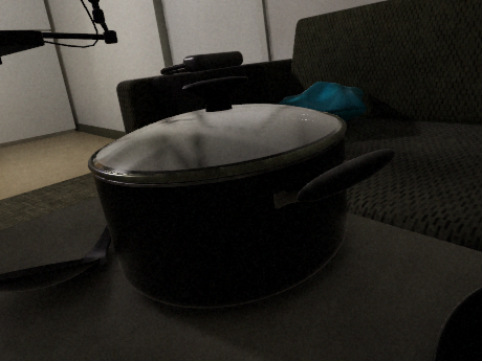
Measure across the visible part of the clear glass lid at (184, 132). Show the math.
True size ≈ 19.4 cm
Edges: (102, 147), (319, 110)
Apparent size = √((319 - 102)² + (147 - 110)²) = 220 px
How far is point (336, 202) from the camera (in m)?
0.269
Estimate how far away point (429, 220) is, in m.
0.410
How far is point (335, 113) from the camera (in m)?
0.774
